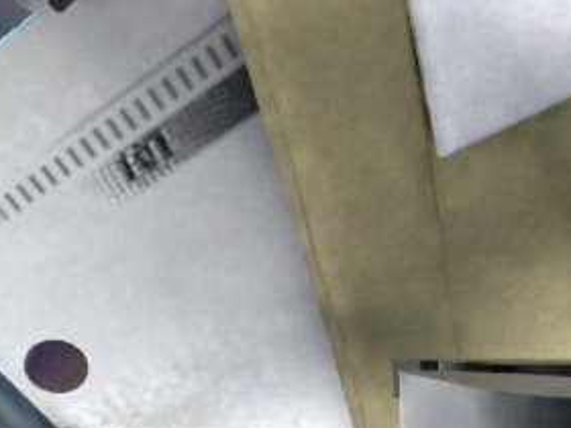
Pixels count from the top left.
Input: From this vantage point, how far off is pixel (x=376, y=270) (inches)? Just the number.
Output: 6.7
Input: Distance from camera to pixel (x=463, y=5): does it exceed 3.6 inches?
Output: Yes
Input: What is the direct line distance between pixel (x=472, y=176) and pixel (x=351, y=353) (inches)? Just the number.
Output: 2.6
Input: distance camera pixel (x=351, y=353)
I need it in inches. Just the number.
Output: 7.1
